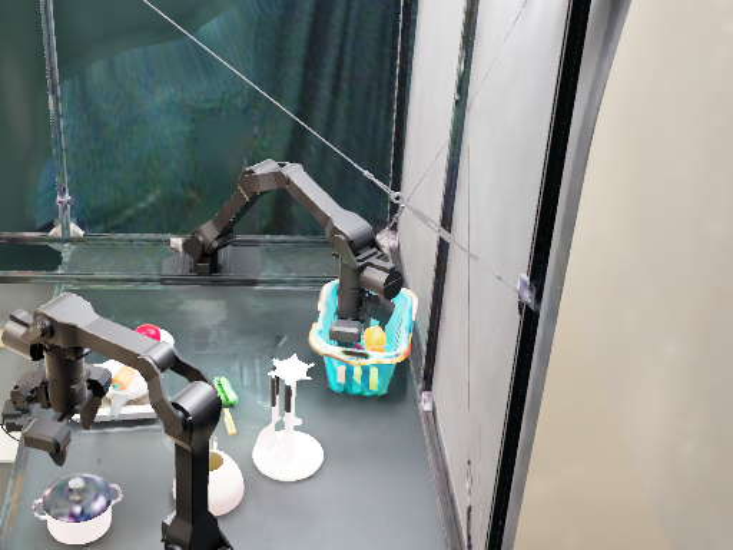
how far the surface at column 434, row 544 from the cookware at pixel column 79, row 500
Answer in meters. They're about 0.59 m apart.
please estimate depth for the surface at column 331, row 294
Answer in meters. 2.34 m from the camera.
Need the farther of the surface at column 225, row 238 and the cookware at pixel column 79, row 500 from the camera. The surface at column 225, row 238, it's more distant.
How much is the distance from the cooking pot at pixel column 89, row 532 to the surface at column 29, row 544? Answer in meters. The distance is about 0.10 m.
how far apart the surface at column 331, row 294 and the surface at column 225, row 238
Answer in meters. Best guess: 0.30 m.
